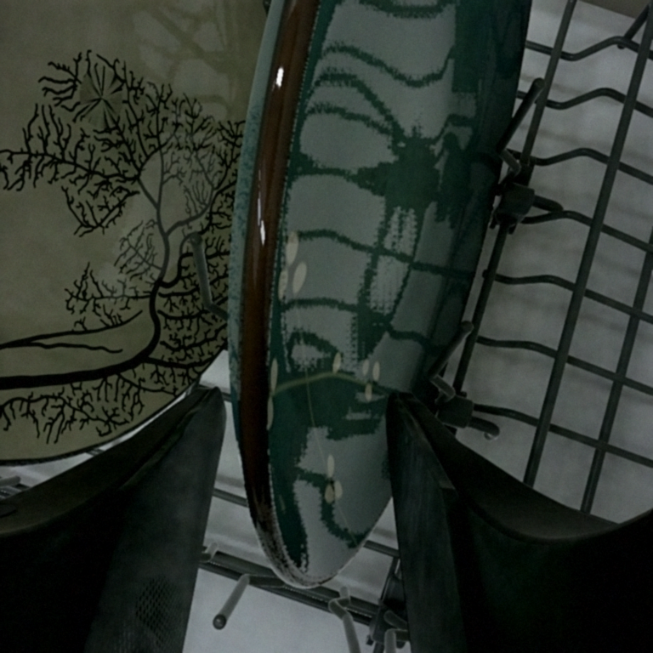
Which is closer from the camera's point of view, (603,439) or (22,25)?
(22,25)

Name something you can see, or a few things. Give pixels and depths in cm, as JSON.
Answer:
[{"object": "grey wire dish rack", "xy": [513, 180], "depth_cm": 27.3}]

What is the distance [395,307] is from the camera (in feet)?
0.754

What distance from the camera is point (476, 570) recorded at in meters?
0.077

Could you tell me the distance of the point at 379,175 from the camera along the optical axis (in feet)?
0.582

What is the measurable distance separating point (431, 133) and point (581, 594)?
7.61 inches

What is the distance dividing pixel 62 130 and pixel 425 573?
0.149 metres

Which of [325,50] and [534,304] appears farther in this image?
[534,304]

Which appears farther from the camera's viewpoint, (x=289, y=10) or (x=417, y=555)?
(x=417, y=555)

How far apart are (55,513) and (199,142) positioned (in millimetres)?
182

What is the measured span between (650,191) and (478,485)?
0.285 meters

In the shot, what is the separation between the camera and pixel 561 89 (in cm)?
32.2

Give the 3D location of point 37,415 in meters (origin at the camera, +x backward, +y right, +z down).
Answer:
(-0.178, -0.084, 0.026)

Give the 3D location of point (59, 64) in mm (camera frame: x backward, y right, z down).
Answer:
(-165, -72, -70)

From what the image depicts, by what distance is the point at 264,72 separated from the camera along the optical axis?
0.076m

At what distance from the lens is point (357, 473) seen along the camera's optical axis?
0.200m

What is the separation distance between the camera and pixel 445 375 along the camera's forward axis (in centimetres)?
30.2

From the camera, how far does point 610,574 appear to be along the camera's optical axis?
4.1 centimetres
